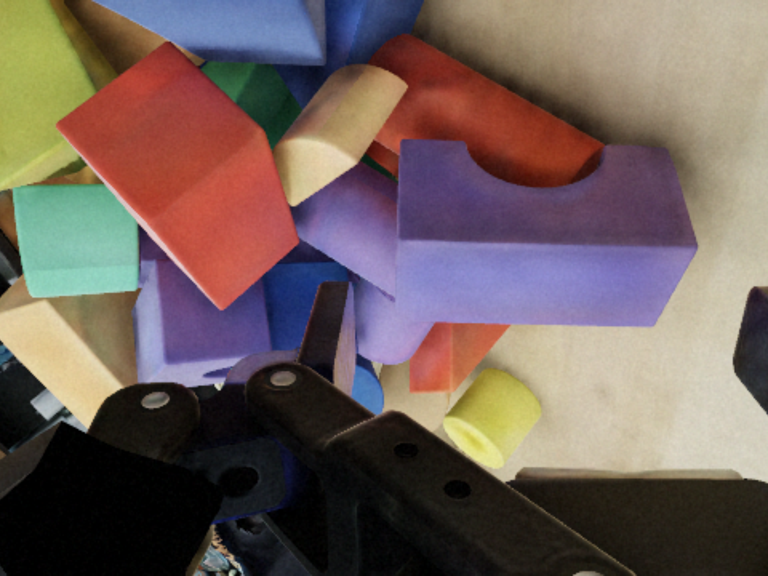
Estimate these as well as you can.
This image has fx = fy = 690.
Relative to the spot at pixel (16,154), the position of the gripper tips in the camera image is lower.
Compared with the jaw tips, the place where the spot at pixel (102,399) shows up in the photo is lower.
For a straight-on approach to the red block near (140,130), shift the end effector 9.7 cm to the left and 3.5 cm up.
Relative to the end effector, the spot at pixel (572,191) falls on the right.
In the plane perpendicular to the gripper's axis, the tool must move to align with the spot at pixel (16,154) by 13.6 cm to the left and 2.5 cm up.
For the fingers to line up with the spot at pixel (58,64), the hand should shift 13.1 cm to the left.
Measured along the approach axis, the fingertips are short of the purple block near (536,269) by 1.8 cm.
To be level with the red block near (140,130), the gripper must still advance 1.9 cm.
